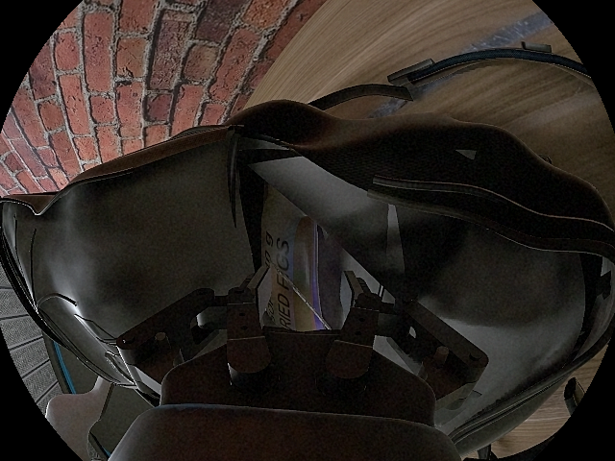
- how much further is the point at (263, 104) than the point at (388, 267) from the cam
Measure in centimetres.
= 3
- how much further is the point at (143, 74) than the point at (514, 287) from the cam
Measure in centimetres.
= 19
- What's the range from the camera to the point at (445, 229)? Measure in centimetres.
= 9
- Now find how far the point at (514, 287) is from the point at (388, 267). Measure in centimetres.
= 7
